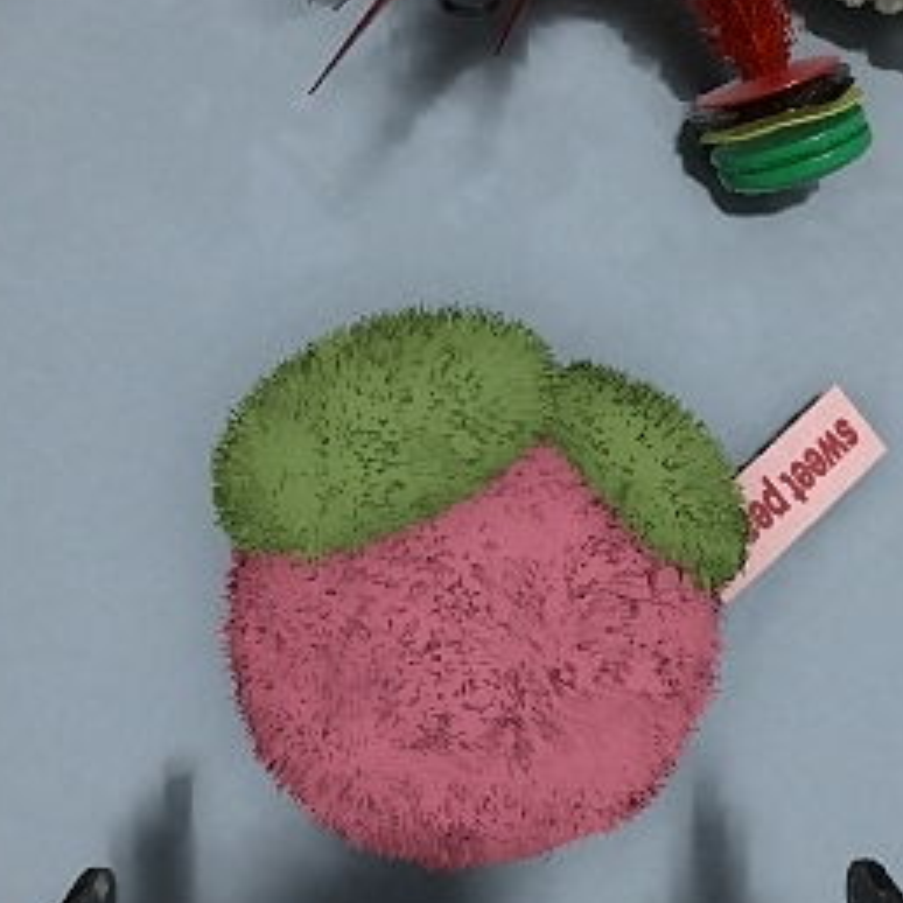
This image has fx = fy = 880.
Is the surface at column 285, row 421 left or right of the gripper, and by how much?

Looks like 3.0 cm left.

Forward distance along the gripper's pointing direction, fingertips to the surface at column 285, row 421?

5.1 cm or so.

